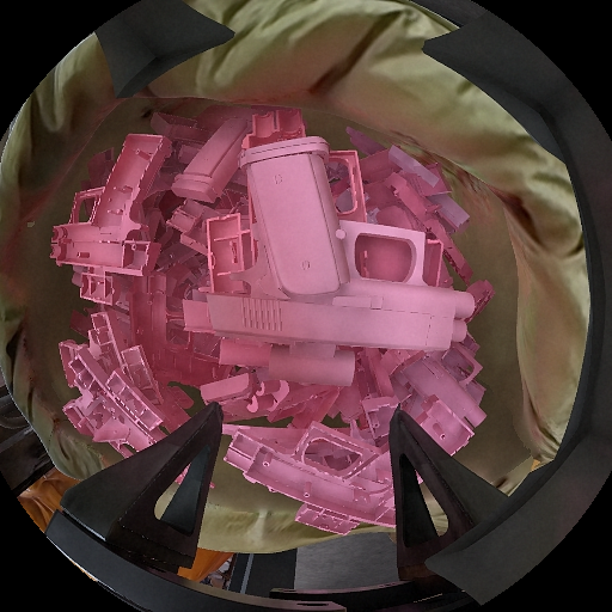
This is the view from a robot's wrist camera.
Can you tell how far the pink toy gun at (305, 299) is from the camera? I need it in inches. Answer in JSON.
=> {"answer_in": 4.5}
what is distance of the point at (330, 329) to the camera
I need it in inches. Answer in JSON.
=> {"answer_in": 4.5}
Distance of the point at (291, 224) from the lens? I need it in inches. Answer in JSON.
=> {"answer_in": 4.1}
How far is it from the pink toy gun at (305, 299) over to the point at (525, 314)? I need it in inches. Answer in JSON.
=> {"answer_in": 4.7}
